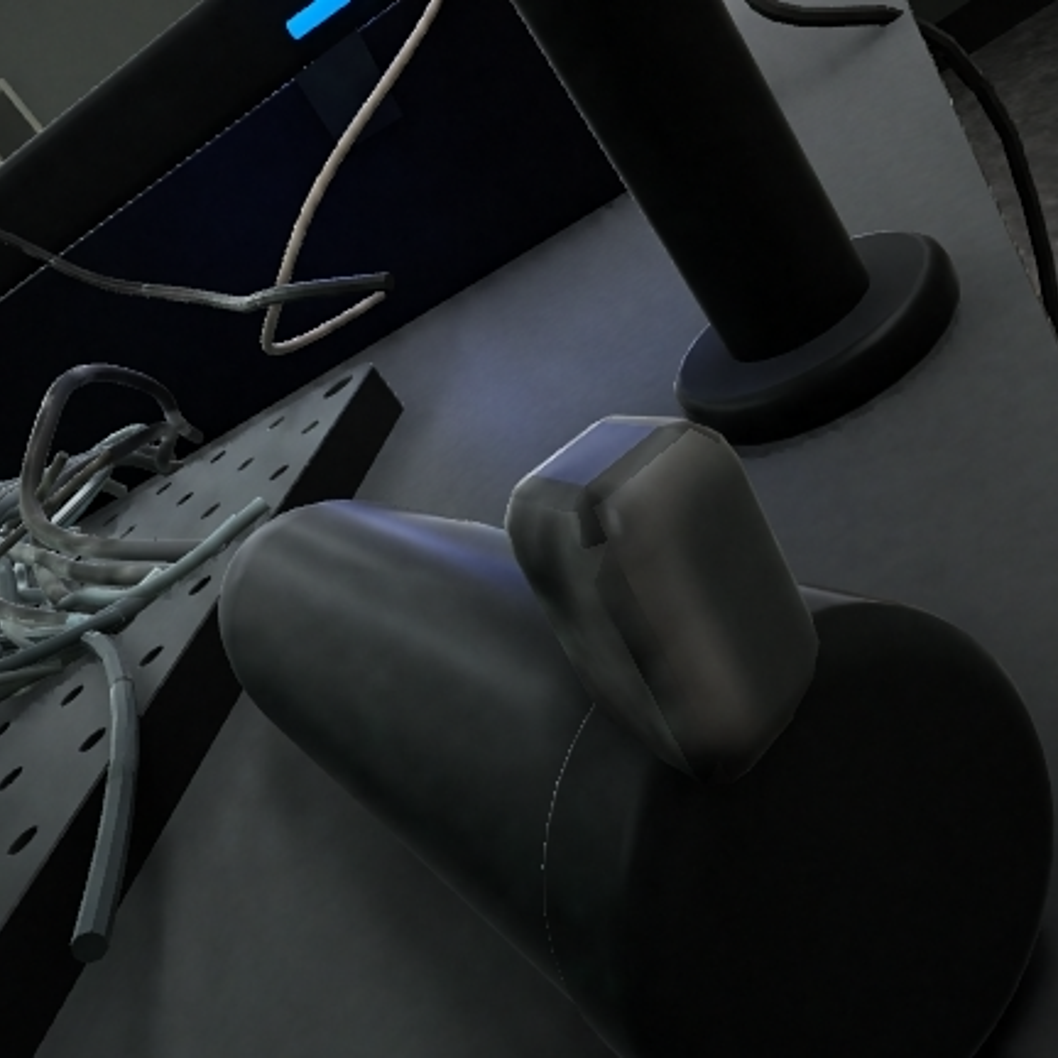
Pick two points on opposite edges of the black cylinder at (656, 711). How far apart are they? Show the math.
Real size ≈ 7.4 cm
Edges: (458, 519), (989, 1033)
Size in pixels = sqrt((989 - 458)^2 + (1033 - 519)^2) = 739 px
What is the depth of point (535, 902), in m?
0.088
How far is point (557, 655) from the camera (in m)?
0.095
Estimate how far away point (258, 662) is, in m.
0.160
